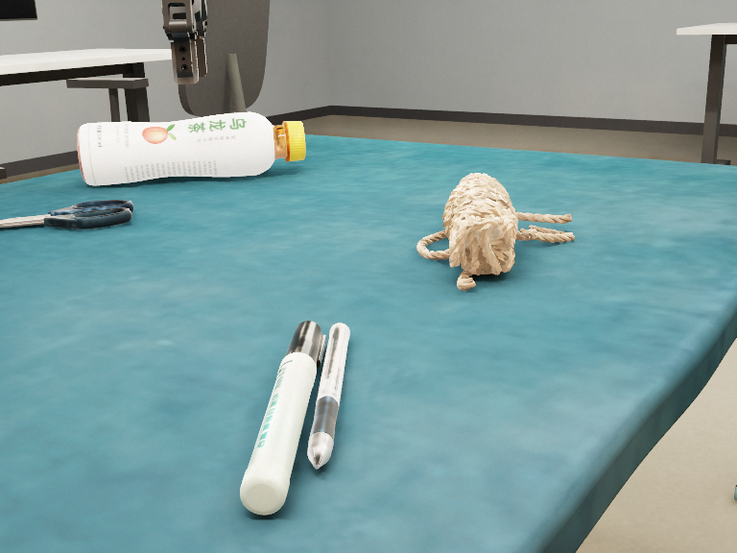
- distance camera to the white pen seen at (332,389): 14 inches
- farther one between the scissors seen at (86,219) and the surface at (316,348): the scissors seen at (86,219)
- sensor-to-white bottle seen at (150,145) distance: 32 inches
- point-to-point distance the surface at (254,516)–the white bottle seen at (150,145): 24 inches
- distance camera to the surface at (509,524): 11 inches
- the surface at (425,200) distance from lens: 29 inches
- real distance the white pen seen at (332,389) to the scissors seen at (86,219): 15 inches
